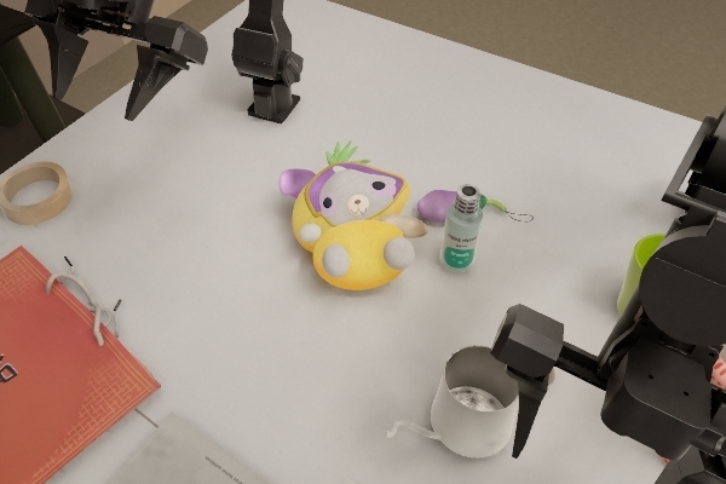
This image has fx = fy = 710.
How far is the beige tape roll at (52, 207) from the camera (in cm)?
94.7
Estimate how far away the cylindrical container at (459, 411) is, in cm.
70.2
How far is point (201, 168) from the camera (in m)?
1.030
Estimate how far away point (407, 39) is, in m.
1.217
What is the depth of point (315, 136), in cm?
106.0
